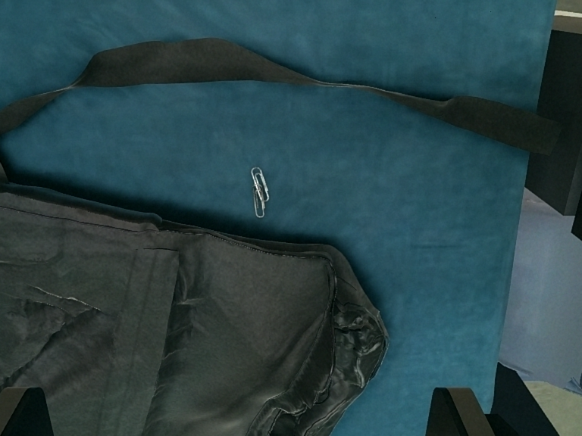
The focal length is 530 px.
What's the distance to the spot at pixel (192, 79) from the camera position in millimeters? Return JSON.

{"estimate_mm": 383}

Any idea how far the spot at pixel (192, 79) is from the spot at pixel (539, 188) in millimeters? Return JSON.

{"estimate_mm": 321}

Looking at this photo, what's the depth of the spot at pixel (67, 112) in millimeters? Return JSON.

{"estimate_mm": 387}

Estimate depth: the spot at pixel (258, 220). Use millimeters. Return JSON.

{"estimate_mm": 433}

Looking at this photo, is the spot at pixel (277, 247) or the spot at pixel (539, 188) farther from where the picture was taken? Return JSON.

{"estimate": "spot at pixel (539, 188)"}

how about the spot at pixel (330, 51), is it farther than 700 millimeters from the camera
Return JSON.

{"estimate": false}

